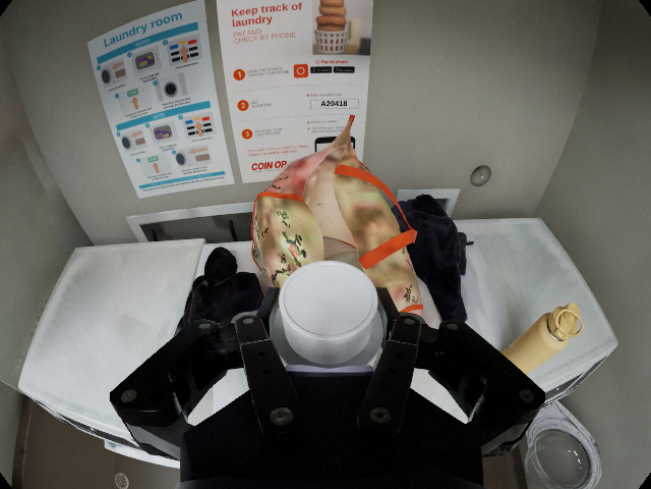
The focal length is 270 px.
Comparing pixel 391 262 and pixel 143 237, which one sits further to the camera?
pixel 143 237

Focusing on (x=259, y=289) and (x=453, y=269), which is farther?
(x=453, y=269)

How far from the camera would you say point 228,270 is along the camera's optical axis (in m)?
0.734

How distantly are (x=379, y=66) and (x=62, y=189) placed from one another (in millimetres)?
1288

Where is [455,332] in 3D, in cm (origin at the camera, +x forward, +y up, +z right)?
(9.9, -3.6, 5.3)

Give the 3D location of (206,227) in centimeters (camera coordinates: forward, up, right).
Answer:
(101.2, 6.6, -46.8)

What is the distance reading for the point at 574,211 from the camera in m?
0.872

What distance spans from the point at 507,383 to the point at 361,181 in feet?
1.872

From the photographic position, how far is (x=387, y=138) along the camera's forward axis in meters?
0.833

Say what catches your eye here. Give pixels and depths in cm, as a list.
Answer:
- patterned bag (289,202): 51.6 cm

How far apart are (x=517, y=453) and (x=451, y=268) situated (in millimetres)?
1598

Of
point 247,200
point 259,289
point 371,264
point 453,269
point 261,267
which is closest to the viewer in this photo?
point 371,264

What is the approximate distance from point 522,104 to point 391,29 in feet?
1.901

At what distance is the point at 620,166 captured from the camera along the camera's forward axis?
22.55 inches

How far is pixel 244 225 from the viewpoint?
1.030 meters

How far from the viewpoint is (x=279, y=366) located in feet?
0.255

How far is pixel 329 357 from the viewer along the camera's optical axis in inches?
4.33

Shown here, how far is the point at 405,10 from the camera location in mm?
535
